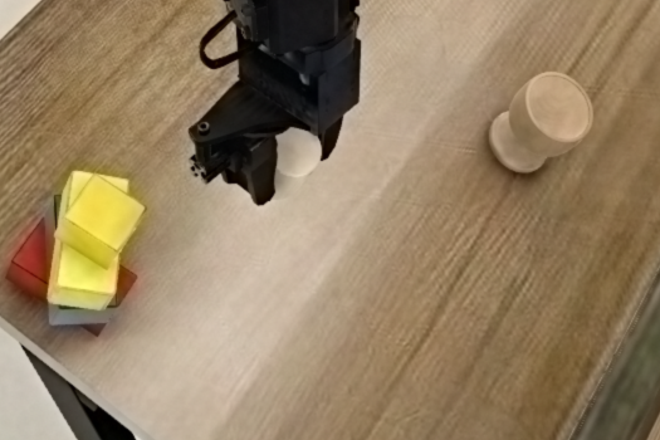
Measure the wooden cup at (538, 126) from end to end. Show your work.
Actual size: about 7.1 cm
Endpoints: (502, 163), (580, 85)
Apparent size = sqrt((580 - 502)^2 + (163 - 85)^2) = 110 px
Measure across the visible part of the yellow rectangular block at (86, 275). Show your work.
Actual size: about 3.2 cm
Endpoints: (51, 270), (116, 280)
Apparent size = sqrt((116 - 51)^2 + (280 - 270)^2) = 66 px
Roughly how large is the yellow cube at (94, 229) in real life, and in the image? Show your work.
Actual size: about 3.8 cm
Endpoints: (79, 252), (121, 189)
Apparent size = sqrt((121 - 79)^2 + (252 - 189)^2) = 76 px
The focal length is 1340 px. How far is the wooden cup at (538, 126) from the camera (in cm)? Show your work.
Distance from the camera = focal length * actual size / apparent size = 1340 * 7.1 / 110 = 86.5 cm
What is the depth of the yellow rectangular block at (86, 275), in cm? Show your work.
Distance from the camera = focal length * actual size / apparent size = 1340 * 3.2 / 66 = 65.0 cm
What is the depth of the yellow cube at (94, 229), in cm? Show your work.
Distance from the camera = focal length * actual size / apparent size = 1340 * 3.8 / 76 = 67.0 cm
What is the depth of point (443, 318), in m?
0.798
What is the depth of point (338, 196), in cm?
80.7
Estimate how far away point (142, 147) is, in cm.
77.6
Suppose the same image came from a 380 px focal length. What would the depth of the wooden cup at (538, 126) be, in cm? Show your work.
Distance from the camera = focal length * actual size / apparent size = 380 * 7.1 / 110 = 24.5 cm
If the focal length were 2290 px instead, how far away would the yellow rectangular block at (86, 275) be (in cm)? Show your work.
Distance from the camera = focal length * actual size / apparent size = 2290 * 3.2 / 66 = 111.0 cm
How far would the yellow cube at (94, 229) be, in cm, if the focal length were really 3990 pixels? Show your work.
Distance from the camera = focal length * actual size / apparent size = 3990 * 3.8 / 76 = 199.5 cm
